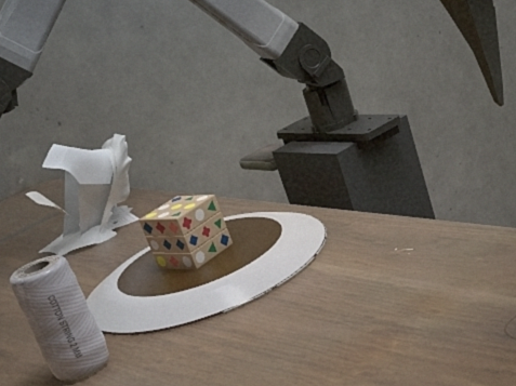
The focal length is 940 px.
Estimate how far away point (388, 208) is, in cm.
131.1
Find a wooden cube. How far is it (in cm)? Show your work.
Position in the image: (203, 233)
Opposite edges: (150, 247), (222, 217)
Apparent size = √((222 - 150)² + (247 - 217)²) = 78 px
Actual size ≈ 7.8 cm
Depth = focal length × actual size / apparent size = 940 × 7.8 / 78 = 94.0 cm
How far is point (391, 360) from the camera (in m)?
0.692
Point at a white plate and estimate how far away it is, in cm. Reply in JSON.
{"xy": [151, 293], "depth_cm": 90.0}
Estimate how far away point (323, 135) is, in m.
1.292
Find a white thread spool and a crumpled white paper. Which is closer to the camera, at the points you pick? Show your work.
White thread spool: at (62, 342), depth ≈ 79.1 cm
Crumpled white paper: at (107, 180), depth ≈ 115.0 cm
Depths: 79.1 < 115.0
Closer to the camera: white thread spool
